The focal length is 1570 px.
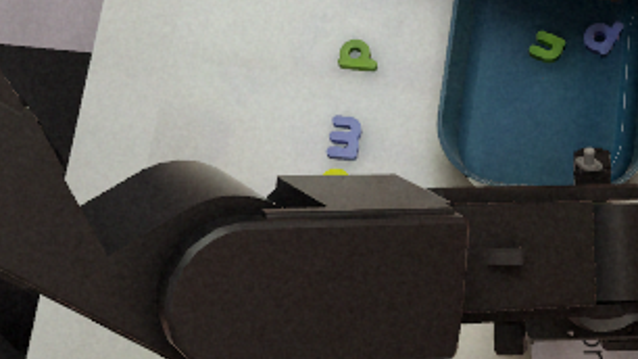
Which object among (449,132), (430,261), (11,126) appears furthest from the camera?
(449,132)

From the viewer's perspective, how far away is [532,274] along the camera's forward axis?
2.908 feet

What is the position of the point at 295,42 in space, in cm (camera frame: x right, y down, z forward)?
(-2.0, -11.2, 129.7)

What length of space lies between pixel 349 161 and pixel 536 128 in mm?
151

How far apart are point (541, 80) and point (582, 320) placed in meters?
0.28

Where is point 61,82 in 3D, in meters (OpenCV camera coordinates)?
(-0.304, -0.115, 1.876)

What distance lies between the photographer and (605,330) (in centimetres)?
103.6

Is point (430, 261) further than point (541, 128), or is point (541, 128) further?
point (541, 128)

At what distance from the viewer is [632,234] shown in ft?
3.00

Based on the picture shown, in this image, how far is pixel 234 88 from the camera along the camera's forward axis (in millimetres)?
1286

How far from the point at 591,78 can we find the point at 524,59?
0.183ft

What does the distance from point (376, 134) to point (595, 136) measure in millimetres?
173

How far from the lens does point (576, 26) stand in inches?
49.91

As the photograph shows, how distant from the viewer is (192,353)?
77.8 centimetres

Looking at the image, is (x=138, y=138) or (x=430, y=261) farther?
(x=138, y=138)

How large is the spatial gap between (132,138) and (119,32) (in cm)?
10.0

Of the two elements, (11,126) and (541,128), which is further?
(541,128)

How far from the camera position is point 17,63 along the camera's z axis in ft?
6.21

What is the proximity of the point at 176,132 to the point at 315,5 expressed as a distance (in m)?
0.16

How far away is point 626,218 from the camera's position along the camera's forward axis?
3.001 ft

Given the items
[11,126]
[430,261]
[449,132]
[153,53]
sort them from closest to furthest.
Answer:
1. [11,126]
2. [430,261]
3. [449,132]
4. [153,53]

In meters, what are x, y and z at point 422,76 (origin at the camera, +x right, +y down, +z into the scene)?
(0.084, -0.084, 1.270)

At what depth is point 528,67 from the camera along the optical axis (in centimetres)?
125.8
